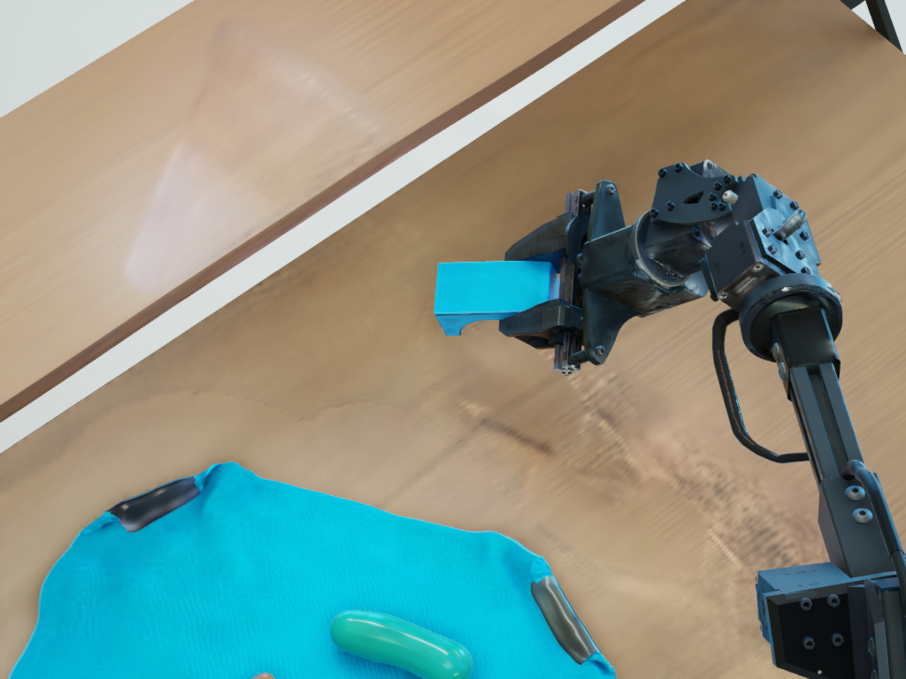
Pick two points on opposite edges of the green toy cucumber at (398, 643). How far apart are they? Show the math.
Actual size ≈ 7.5 cm
Endpoints: (331, 620), (472, 669)
Size in pixels = √((472 − 331)² + (669 − 620)²) = 149 px
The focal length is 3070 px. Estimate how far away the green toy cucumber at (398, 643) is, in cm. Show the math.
Distance = focal length × actual size ÷ size in pixels = 3070 × 7.5 ÷ 149 = 154.5 cm
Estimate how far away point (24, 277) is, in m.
1.529
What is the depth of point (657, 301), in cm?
157.1
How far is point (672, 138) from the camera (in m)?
1.756
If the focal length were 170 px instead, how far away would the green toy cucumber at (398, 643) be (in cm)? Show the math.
Distance = focal length × actual size ÷ size in pixels = 170 × 7.5 ÷ 149 = 8.6 cm
